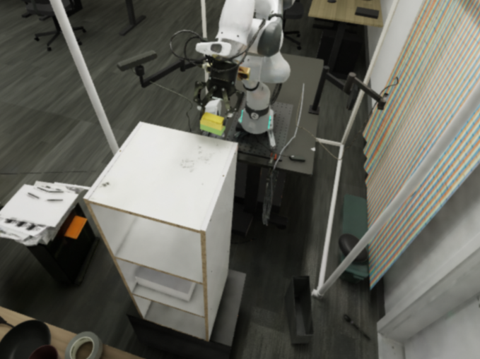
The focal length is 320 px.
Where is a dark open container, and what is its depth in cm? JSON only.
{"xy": [303, 305], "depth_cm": 184.0}
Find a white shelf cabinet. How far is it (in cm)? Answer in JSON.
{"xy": [141, 220], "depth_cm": 106.0}
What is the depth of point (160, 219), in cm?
73.2
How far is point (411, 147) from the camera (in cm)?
173.3
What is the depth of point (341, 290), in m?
1.982
